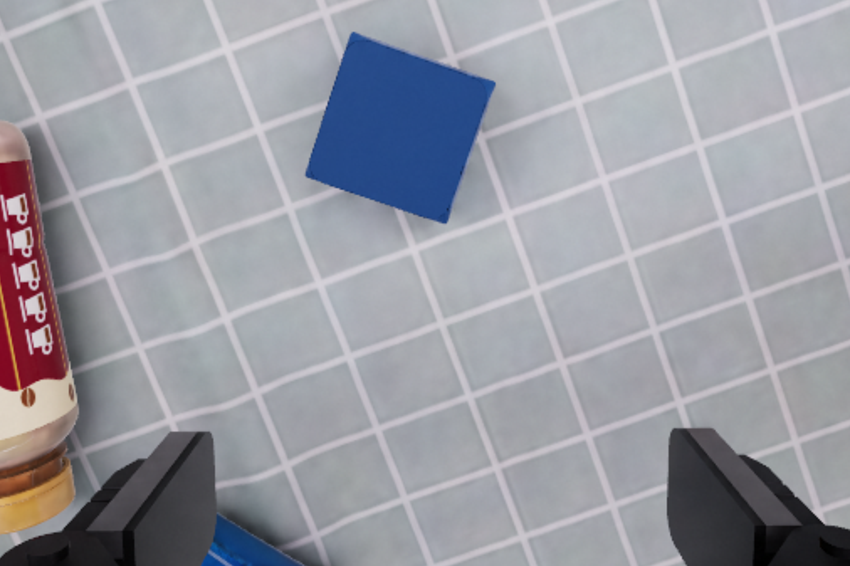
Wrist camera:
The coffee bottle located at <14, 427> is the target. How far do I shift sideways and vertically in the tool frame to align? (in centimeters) Left 17.2 cm / down 5.7 cm
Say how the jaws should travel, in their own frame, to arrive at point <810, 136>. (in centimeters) Right 17.3 cm / up 6.0 cm / forward 20.7 cm
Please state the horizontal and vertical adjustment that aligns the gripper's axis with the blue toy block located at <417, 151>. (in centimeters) Left 0.7 cm / up 5.5 cm
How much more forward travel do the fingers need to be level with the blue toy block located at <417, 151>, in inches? 5.7 in
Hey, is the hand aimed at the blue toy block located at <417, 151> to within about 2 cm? No
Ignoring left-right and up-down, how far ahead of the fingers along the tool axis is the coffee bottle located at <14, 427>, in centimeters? 15.5 cm
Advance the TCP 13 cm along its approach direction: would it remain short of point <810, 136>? Yes
